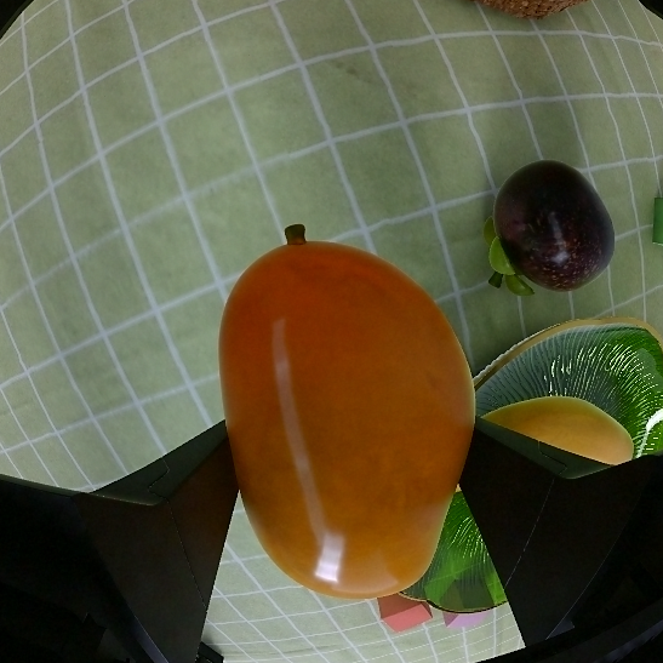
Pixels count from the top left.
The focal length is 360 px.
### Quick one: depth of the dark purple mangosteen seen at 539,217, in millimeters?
about 127 mm

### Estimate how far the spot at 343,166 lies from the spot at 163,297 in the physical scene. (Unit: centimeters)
about 11.5 cm

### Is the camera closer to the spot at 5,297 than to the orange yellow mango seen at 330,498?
nope

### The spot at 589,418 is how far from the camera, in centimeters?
about 17.6 cm

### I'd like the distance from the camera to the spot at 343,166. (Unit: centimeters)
about 16.7 cm

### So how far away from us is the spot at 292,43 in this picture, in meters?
about 0.147 m

